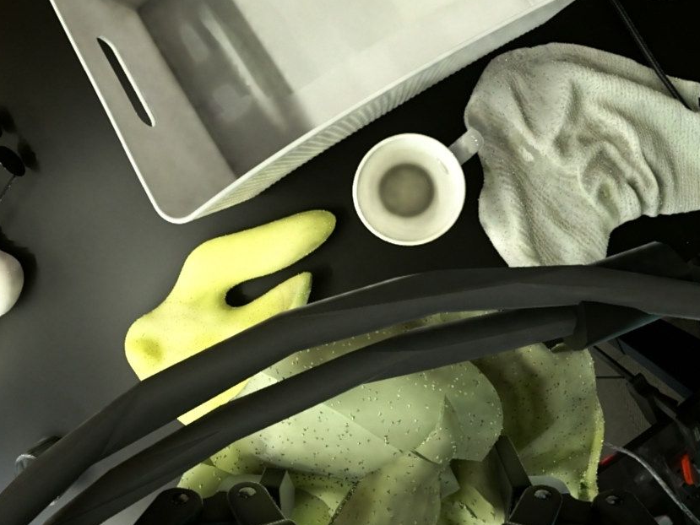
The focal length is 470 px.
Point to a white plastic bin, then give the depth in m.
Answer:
[272, 61], 0.436 m

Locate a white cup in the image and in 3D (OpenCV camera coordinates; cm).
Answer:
(417, 185), at (6.4, -7.4, 43.9)

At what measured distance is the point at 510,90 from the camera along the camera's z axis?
39.8 centimetres

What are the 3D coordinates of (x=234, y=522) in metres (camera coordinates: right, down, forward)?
(-0.033, 0.071, 0.113)

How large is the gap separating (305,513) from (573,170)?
381 millimetres

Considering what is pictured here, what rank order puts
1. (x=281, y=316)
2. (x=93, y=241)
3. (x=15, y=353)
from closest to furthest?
(x=281, y=316) < (x=93, y=241) < (x=15, y=353)

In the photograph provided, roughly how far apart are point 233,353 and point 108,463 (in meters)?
0.635

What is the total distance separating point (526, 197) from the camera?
0.420m

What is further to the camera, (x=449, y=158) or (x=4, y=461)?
(x=4, y=461)

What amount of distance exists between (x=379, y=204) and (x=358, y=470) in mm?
325

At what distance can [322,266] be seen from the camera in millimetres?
464

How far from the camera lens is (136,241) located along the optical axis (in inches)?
18.96

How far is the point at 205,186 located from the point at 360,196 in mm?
134

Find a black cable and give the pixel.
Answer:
[670, 87]

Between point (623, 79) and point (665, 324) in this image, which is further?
point (665, 324)

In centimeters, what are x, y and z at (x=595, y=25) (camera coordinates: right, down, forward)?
(25.0, -25.2, 40.0)

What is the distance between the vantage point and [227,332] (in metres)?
0.440

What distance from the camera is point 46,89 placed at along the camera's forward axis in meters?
0.469

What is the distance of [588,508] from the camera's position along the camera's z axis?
0.109 m

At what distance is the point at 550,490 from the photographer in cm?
11.3
